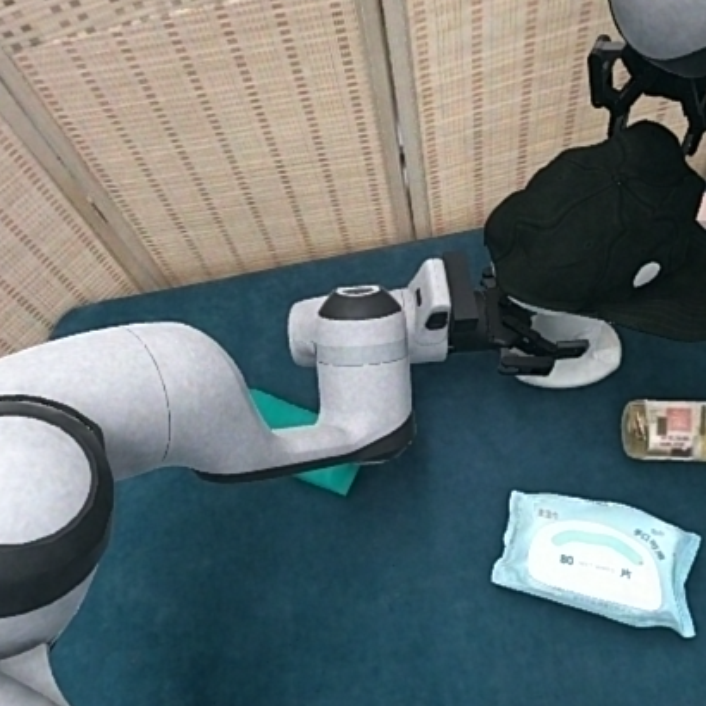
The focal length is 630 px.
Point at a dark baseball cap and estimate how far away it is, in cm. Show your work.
Position in the image: (532, 233)
Edge pixels: (556, 155), (660, 337)
Size in the image = sqrt((660 - 556)^2 + (337 - 155)^2) = 210 px
Physical size: about 19.3 cm
Distance from the camera = focal length * physical size / size in the image = 630 * 19.3 / 210 = 57.9 cm
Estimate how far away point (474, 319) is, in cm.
65.8
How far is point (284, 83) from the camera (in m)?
0.879
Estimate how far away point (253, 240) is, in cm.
112.1
